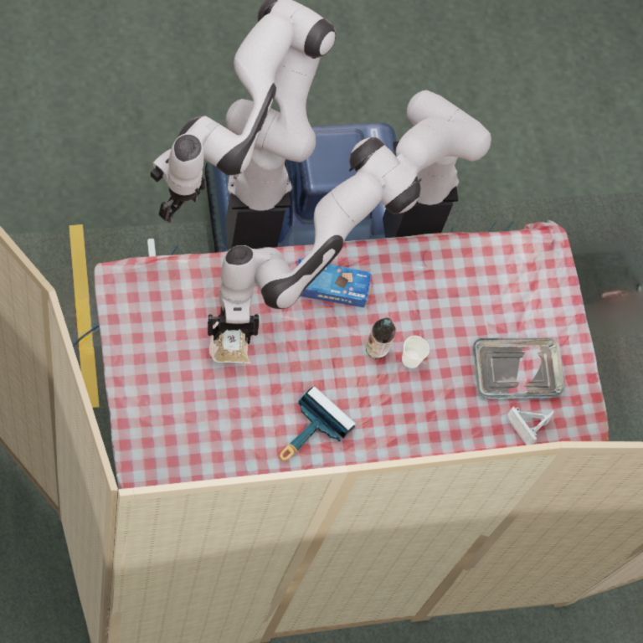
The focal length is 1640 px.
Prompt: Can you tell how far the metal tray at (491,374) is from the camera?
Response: approximately 15.2 ft

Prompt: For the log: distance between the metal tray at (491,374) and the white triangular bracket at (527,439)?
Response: approximately 0.7 ft

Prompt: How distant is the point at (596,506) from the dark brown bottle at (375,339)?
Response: approximately 2.7 ft

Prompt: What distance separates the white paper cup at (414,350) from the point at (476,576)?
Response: approximately 2.1 ft

